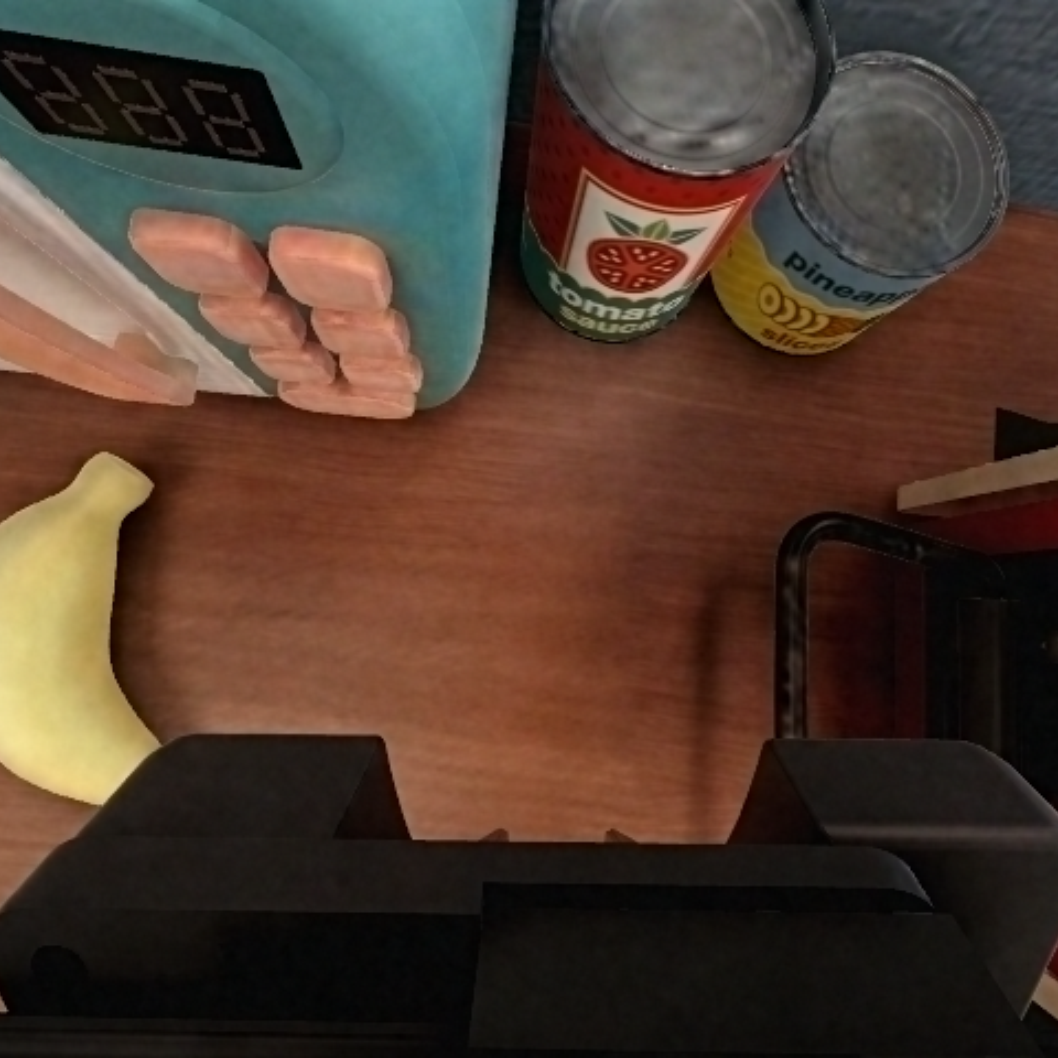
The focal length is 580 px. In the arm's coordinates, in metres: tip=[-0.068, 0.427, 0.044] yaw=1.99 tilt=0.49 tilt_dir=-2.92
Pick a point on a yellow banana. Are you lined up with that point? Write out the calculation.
Yellow banana: pixel (36, 704)
Going straight down, the gripper lands at: (544, 798)
Error right in the image ~ -0.131 m
Error up in the image ~ 0.035 m
Image right, in the arm's axes = (cos(yaw), sin(yaw)) = (cos(1.99), sin(1.99)) = (-0.407, 0.913)
Image up, in the arm's axes = (-sin(yaw), cos(yaw)) = (-0.913, -0.407)
Move = error right * image right + error up * image up = -0.131 * (-0.407, 0.913) + 0.035 * (-0.913, -0.407) = (0.021, -0.134) m
Target = tip + move = (-0.068, 0.427) + (0.021, -0.134) = (-0.047, 0.293) m
Length of the move = sqrt(0.021**2 + (-0.134)**2) = 0.136 m
Lined up (within 0.02 m)? 0.136 >= 0.02, so no
